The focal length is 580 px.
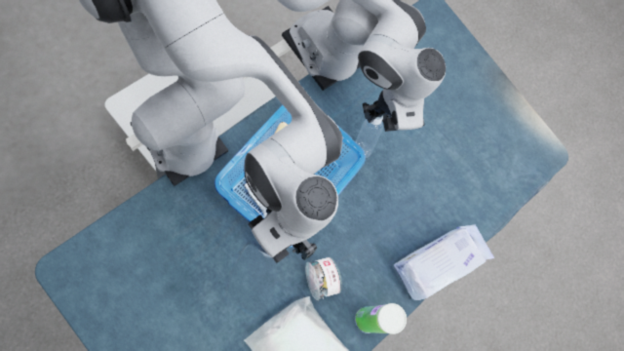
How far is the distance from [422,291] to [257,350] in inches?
17.58

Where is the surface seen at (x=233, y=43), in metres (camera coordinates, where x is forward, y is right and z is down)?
(0.906, -0.122, -0.205)

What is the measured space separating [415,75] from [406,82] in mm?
38

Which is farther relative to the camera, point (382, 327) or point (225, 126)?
point (225, 126)

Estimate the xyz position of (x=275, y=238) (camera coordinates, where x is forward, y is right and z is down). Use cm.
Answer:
(104.1, -6.5, 11.2)

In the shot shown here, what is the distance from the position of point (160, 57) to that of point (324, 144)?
0.363 metres

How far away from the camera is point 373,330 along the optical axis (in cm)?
142.0

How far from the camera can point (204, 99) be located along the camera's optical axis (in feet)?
3.888

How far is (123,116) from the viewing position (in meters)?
2.110

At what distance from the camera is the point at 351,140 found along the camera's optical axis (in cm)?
155.1

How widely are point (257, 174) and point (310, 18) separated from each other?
81.9cm

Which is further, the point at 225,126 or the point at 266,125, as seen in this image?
the point at 225,126

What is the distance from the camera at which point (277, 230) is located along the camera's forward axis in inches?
40.94

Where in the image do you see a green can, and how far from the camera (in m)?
(363, 321), 1.469 m

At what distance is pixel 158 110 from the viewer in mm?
1158

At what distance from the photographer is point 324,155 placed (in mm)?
990

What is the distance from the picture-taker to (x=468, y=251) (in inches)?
61.43

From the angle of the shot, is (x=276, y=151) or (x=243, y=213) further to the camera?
(x=243, y=213)
